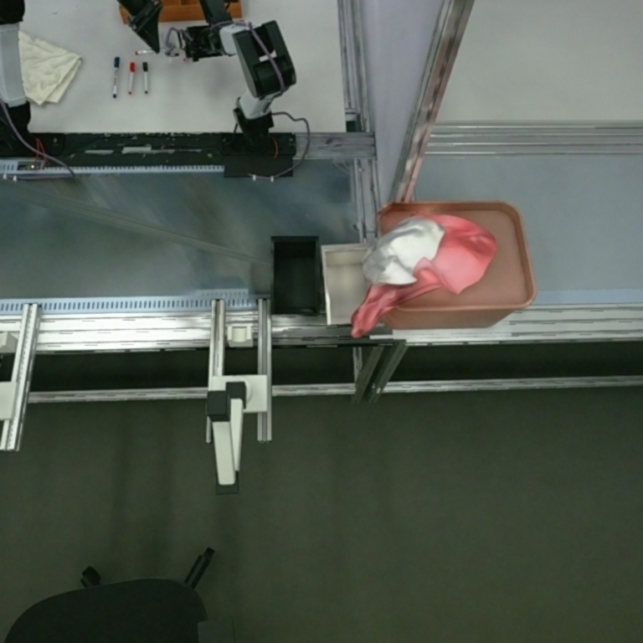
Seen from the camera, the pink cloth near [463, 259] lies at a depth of 3.8 ft.
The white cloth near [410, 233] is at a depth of 3.8 ft.
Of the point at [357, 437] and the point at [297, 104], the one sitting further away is the point at [357, 437].
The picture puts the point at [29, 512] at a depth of 6.1 ft.
